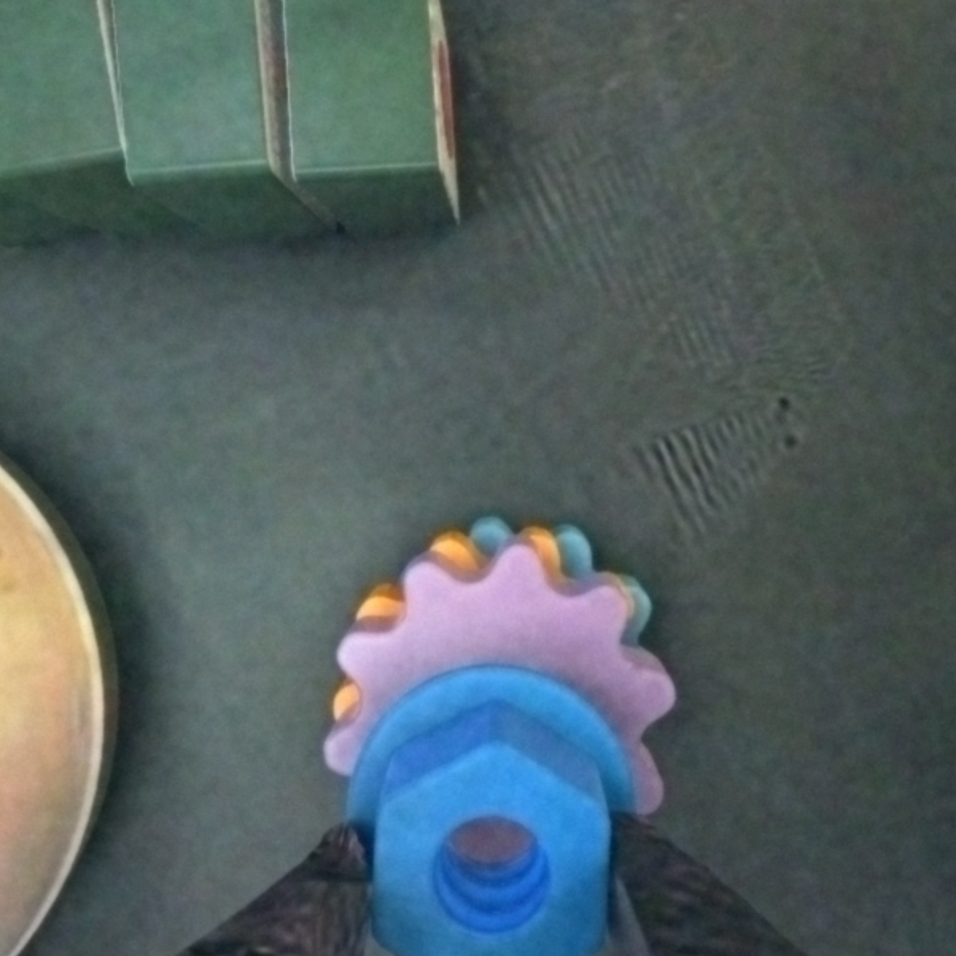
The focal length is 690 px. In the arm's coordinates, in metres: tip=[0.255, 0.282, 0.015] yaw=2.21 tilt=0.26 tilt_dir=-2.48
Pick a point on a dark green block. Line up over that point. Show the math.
Dark green block: pixel (363, 13)
Where the gripper would land: (498, 673)
Error right in the picture ≈ -0.018 m
Error up in the picture ≈ 0.106 m
Picture right, in the arm's axes = (cos(yaw), sin(yaw)) = (cos(2.21), sin(2.21)) = (-0.597, 0.803)
Picture up, in the arm's axes = (-sin(yaw), cos(yaw)) = (-0.803, -0.597)
Move = error right × picture right + error up × picture up = -0.018 × (-0.597, 0.803) + 0.106 × (-0.803, -0.597) = (-0.074, -0.078) m
New position = tip + move = (0.255, 0.282) + (-0.074, -0.078) = (0.181, 0.204) m
Length of the move = √((-0.074)² + (-0.078)²) = 0.108 m
Lined up to begin with (within 0.02 m)? 0.108 ≥ 0.02, so no
